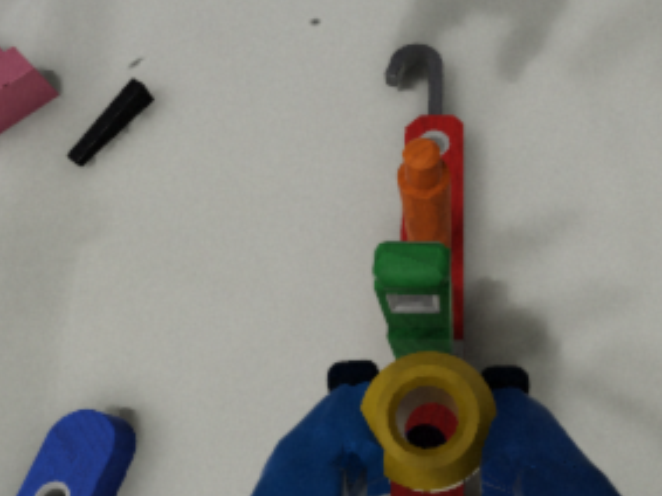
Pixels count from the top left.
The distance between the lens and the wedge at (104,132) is 275 mm.
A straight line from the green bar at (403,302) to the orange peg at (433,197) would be 39 mm long.
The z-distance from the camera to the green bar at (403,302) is 130 mm.
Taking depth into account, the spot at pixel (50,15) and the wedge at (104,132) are 86 mm apart.
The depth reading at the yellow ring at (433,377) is 102 mm.
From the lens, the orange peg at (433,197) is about 156 mm away.
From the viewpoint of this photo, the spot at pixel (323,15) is 292 mm away.
